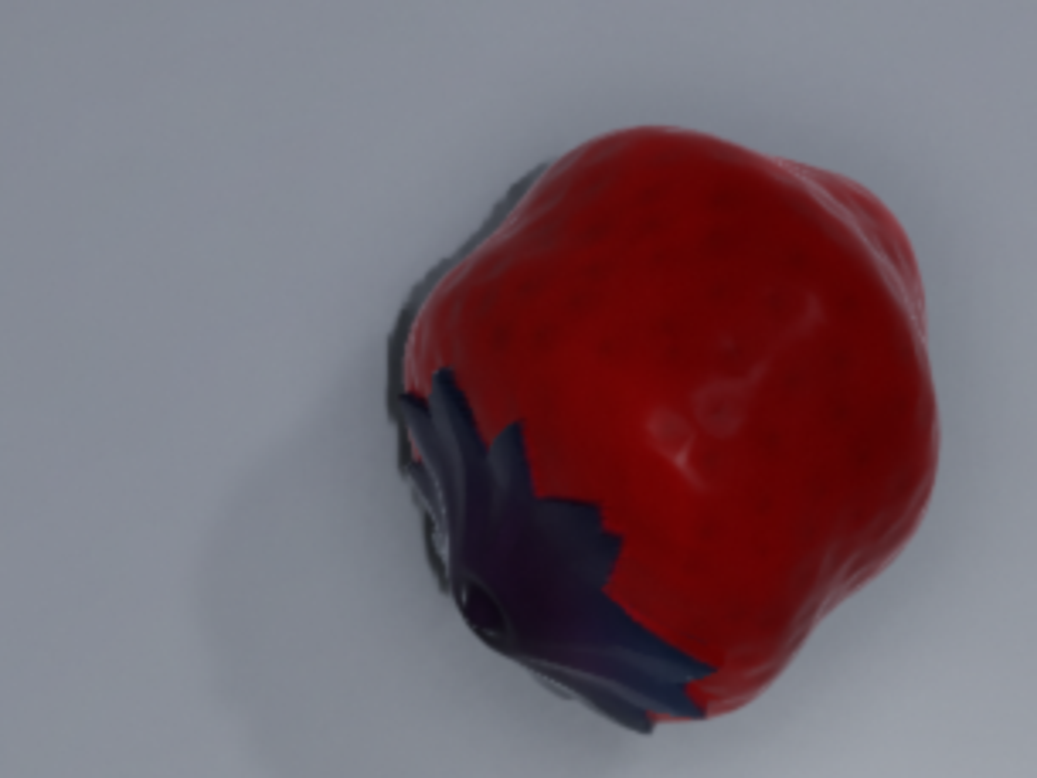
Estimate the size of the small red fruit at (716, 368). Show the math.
Real span ≈ 4.5 cm
Edges: (464, 621), (883, 202)
Span in pixels = √((883 − 464)² + (621 − 202)²) = 593 px
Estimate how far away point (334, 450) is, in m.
0.212
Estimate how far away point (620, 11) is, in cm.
21.7
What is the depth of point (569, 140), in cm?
21.6
